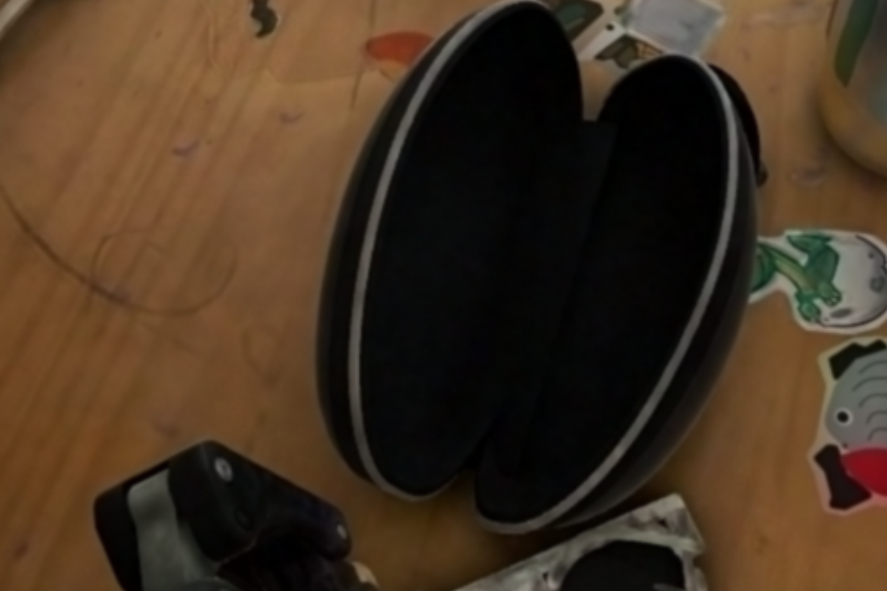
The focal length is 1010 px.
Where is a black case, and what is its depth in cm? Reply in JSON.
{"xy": [550, 370], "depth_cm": 31.9}
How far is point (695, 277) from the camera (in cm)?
32.8
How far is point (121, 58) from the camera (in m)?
0.375
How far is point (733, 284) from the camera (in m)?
0.276
